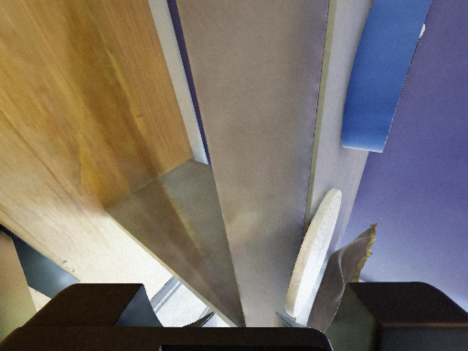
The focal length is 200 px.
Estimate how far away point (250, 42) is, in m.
0.09
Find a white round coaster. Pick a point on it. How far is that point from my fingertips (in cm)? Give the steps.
Where the fingertips would meet: at (245, 317), depth ≈ 13.6 cm
White round coaster: at (300, 275), depth ≈ 11.7 cm
Ahead = object depth − fingertip depth = 11.7 − 13.6 = -1.9 cm
Right of the fingertips ≈ 3.2 cm
Down from the fingertips ≈ -3.9 cm
Distance = √(ahead² + right² + down²) = √((-1.9)² + 3.2² + (-3.9)²) = 5.4 cm
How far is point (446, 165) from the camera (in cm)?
44.0
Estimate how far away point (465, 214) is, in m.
0.47
